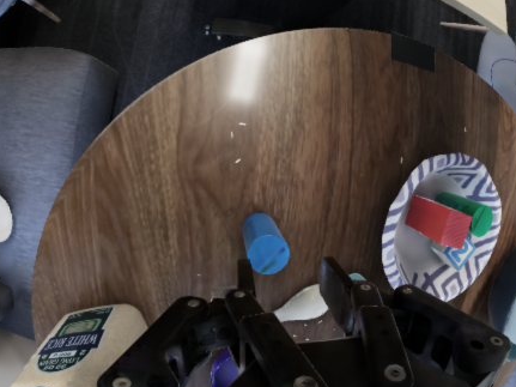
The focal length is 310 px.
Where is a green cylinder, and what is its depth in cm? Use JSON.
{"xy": [462, 204], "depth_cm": 21.7}
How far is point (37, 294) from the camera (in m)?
0.288
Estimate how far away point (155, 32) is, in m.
1.135
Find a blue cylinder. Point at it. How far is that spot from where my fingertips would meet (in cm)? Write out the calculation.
Where the fingertips would meet: at (285, 274), depth ≈ 16.9 cm
Blue cylinder: at (256, 229), depth ≈ 22.3 cm
Ahead = object depth − fingertip depth = 22.3 − 16.9 = 5.4 cm
Right of the fingertips ≈ -1.1 cm
Down from the fingertips ≈ -2.5 cm
Distance = √(ahead² + right² + down²) = √(5.4² + (-1.1)² + (-2.5)²) = 6.1 cm
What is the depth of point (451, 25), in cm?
101.6
